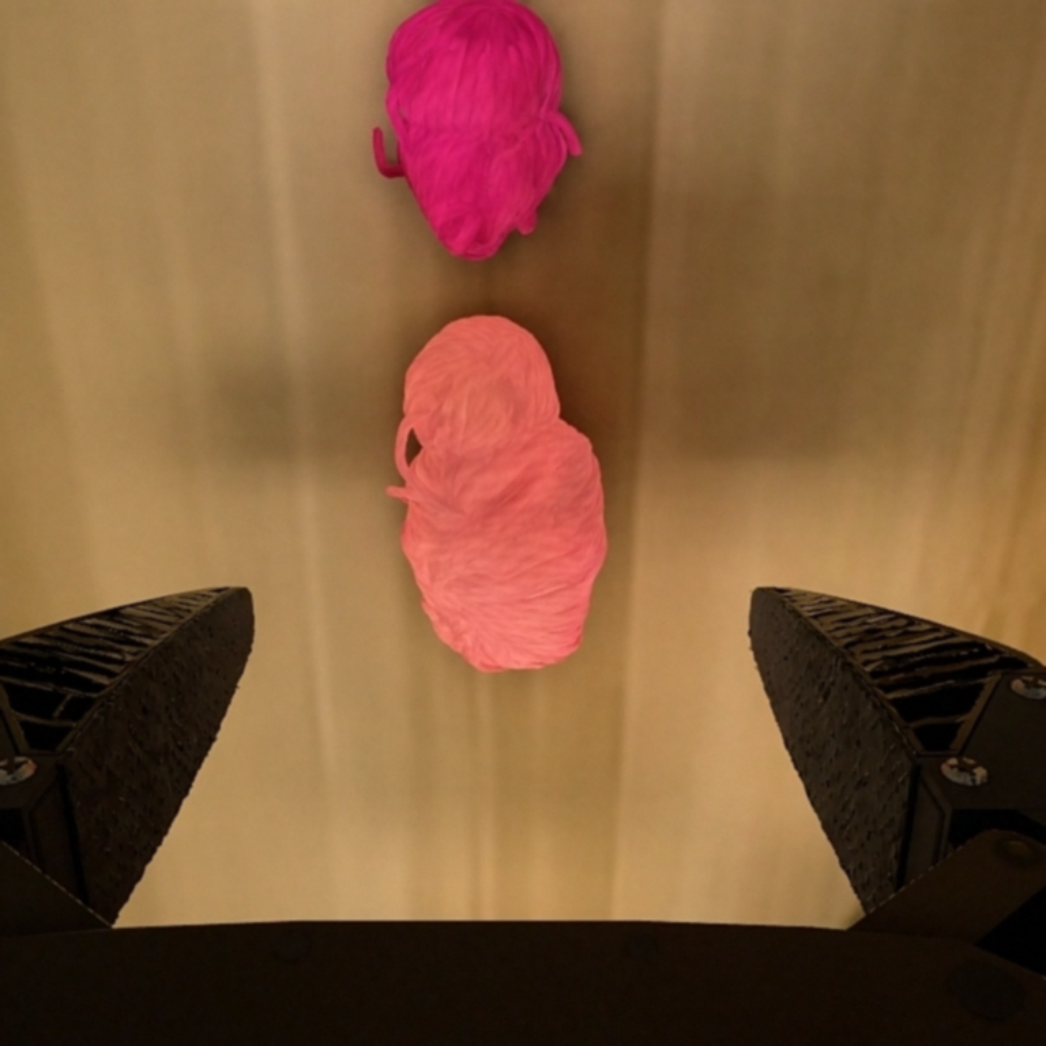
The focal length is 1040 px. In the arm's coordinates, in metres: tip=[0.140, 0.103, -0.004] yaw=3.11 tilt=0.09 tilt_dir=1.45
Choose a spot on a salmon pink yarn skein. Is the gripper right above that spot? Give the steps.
Salmon pink yarn skein: at (469, 549)
Where the gripper would land: (507, 498)
Offset right in the image ≈ -0.009 m
Offset up in the image ≈ -0.012 m
Image right, in the arm's axes = (cos(yaw), sin(yaw)) = (cos(3.11), sin(3.11)) = (-1.000, 0.032)
Image up, in the arm's axes = (-sin(yaw), cos(yaw)) = (-0.032, -1.000)
Move = offset right × image right + offset up × image up = -0.009 × (-1.000, 0.032) + (-0.012) × (-0.032, -1.000) = (0.009, 0.012) m
Goal = tip + move = (0.140, 0.103) + (0.009, 0.012) = (0.149, 0.115) m
Distance to move = √(0.009² + 0.012²) = 0.015 m
Lined up (within 0.02 m)? 0.015 < 0.02, so yes
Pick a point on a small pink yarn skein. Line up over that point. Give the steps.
Small pink yarn skein: at (489, 116)
Where the gripper would land: (507, 498)
Offset right in the image ≈ -0.004 m
Offset up in the image ≈ 0.080 m
Image right, in the arm's axes = (cos(yaw), sin(yaw)) = (cos(3.11), sin(3.11)) = (-1.000, 0.032)
Image up, in the arm's axes = (-sin(yaw), cos(yaw)) = (-0.032, -1.000)
Move = offset right × image right + offset up × image up = -0.004 × (-1.000, 0.032) + 0.080 × (-0.032, -1.000) = (0.001, -0.080) m
Goal = tip + move = (0.140, 0.103) + (0.001, -0.080) = (0.141, 0.023) m
Distance to move = √(0.001² + (-0.080)²) = 0.080 m
Lined up before moving (within 0.02 m)? 0.080 ≥ 0.02, so no
